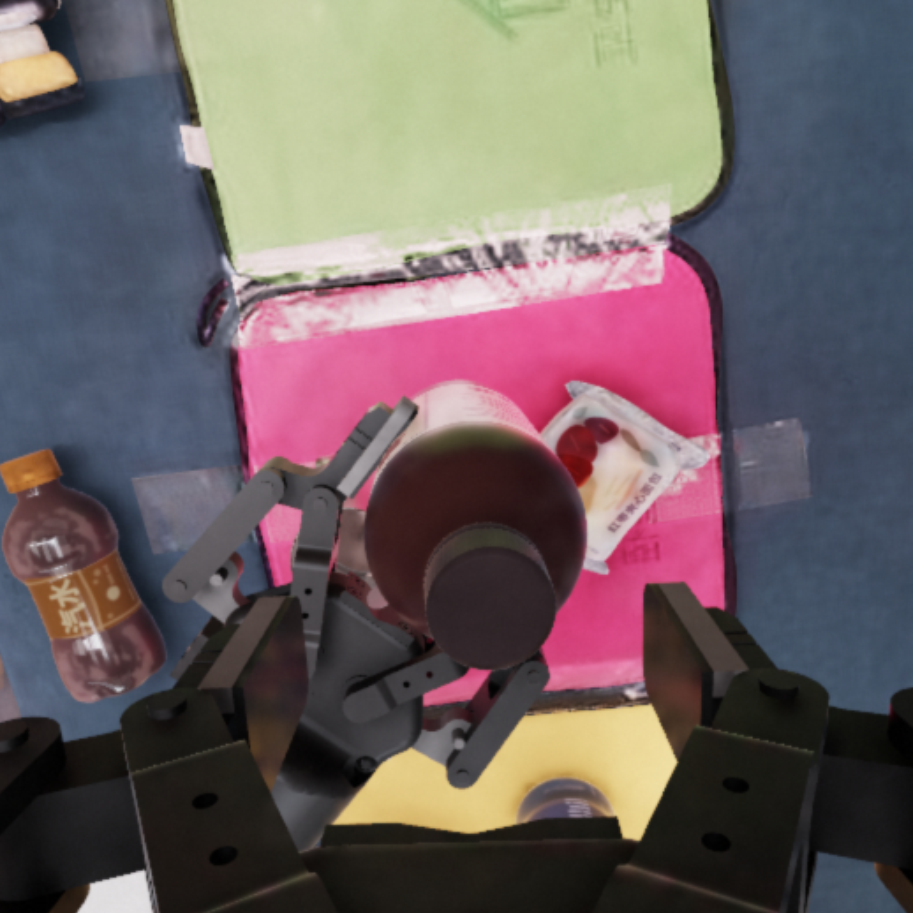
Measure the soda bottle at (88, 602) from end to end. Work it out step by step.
True size ≈ 13.6 cm
Endpoints: (33, 486), (130, 690)
Size in the image = √((130 − 33)² + (690 − 486)²) = 226 px
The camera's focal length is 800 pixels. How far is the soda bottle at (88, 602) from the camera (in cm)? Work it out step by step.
Depth = focal length × true size ÷ size in the image = 800 × 13.6 ÷ 226 = 48.1 cm
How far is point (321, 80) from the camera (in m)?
0.451
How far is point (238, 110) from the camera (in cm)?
45.6
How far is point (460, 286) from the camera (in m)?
0.477
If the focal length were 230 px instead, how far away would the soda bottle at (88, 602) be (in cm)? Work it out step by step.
Depth = focal length × true size ÷ size in the image = 230 × 13.6 ÷ 226 = 13.8 cm
